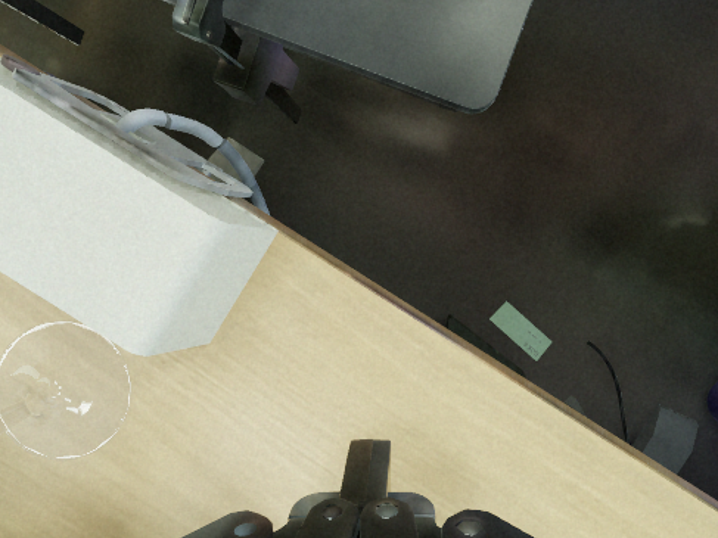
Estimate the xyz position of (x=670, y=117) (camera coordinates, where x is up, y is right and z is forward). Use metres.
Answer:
(0.320, 0.645, 0.941)

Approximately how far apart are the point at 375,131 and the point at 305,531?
0.957 metres

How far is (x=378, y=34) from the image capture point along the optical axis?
282 millimetres

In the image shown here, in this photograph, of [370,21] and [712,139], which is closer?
[370,21]

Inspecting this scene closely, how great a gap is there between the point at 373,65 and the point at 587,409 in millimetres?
966

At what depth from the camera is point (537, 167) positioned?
3.215 feet

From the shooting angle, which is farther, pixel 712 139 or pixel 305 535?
pixel 712 139

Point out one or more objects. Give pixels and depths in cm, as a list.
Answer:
- white box (65, 230): 24.2 cm

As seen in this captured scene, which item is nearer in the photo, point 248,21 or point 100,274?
point 100,274

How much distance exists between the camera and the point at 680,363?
0.999 metres

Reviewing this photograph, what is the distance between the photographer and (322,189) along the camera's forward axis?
102.9cm

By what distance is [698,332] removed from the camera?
38.89 inches

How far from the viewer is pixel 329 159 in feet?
3.347

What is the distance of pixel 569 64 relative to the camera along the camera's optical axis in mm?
948

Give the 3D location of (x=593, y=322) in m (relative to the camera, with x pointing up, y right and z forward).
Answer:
(-0.099, 0.489, 1.006)

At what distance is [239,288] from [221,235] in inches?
2.15

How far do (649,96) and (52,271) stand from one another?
42.48 inches

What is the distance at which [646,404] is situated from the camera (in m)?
1.016
